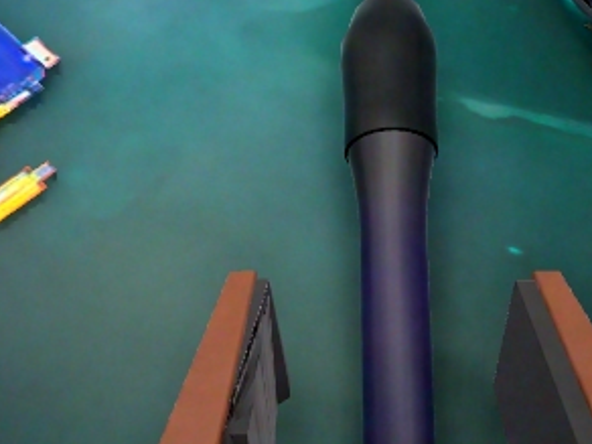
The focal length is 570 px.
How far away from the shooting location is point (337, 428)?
112 millimetres

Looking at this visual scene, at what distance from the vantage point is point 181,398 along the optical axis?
7.1 centimetres

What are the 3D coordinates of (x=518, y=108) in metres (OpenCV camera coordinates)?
(0.059, -0.030, 0.147)

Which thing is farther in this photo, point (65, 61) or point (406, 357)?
point (65, 61)

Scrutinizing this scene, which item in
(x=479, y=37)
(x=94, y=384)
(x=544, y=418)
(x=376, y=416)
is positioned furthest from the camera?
(x=479, y=37)

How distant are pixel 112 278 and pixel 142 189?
0.02 meters

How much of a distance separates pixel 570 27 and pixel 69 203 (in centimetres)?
14.4

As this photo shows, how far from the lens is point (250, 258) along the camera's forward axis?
13.2cm

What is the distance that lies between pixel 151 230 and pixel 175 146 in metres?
0.02

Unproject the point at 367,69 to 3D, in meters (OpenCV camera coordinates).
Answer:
(0.016, -0.034, 0.128)

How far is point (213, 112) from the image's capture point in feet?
0.51

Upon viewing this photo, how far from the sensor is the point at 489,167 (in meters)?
0.14

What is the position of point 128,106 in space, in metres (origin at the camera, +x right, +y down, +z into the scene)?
(-0.044, -0.031, 0.157)

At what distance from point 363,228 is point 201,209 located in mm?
43

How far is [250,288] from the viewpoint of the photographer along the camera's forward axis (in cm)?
8.8

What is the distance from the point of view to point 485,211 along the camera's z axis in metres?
0.13

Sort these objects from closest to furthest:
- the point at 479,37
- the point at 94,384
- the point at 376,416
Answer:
the point at 376,416 < the point at 94,384 < the point at 479,37

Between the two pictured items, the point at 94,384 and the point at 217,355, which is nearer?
the point at 217,355

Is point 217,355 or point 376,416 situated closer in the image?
point 217,355

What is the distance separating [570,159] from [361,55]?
0.06 m

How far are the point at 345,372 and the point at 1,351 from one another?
73 millimetres

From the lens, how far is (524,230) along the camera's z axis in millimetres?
129

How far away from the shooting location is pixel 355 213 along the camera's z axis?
0.14m
